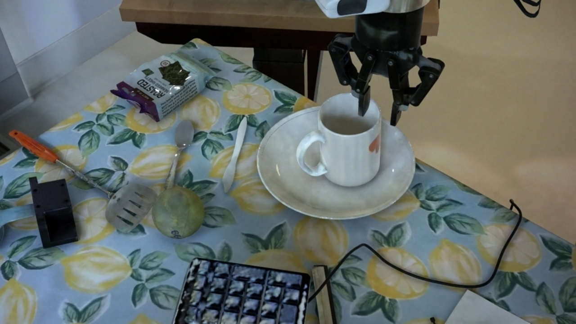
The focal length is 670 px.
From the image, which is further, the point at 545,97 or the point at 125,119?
the point at 545,97

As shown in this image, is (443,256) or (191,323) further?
(443,256)

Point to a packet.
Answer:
[153,90]

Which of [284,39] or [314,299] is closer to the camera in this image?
[314,299]

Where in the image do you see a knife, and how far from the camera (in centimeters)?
[227,180], 94.4 centimeters

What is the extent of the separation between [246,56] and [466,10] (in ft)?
2.820

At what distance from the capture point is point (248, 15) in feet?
4.187

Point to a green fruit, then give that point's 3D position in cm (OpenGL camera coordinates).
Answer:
[182,217], at (-13.0, -6.9, -83.4)

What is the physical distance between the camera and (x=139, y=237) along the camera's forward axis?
883 millimetres

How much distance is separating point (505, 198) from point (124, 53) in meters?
1.387

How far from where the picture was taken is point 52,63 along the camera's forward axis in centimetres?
226.4

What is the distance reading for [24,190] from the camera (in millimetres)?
946

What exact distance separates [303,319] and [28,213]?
41.0cm

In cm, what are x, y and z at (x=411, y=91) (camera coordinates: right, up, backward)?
(14.8, 8.4, -80.3)

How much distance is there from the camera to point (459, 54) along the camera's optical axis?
7.710ft

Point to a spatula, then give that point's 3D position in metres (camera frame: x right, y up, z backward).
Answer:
(111, 217), at (-0.234, -0.073, -0.895)

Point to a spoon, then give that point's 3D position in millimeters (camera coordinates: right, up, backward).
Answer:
[183, 130], at (-156, 47, -1006)

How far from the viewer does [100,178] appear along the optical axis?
3.140ft

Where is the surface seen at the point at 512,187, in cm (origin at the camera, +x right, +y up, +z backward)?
(64.2, -7.4, -192.1)

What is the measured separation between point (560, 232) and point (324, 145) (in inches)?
45.87

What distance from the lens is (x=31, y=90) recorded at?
2.245 metres

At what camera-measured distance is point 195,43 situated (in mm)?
1172

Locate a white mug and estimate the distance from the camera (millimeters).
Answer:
(360, 162), 887 millimeters
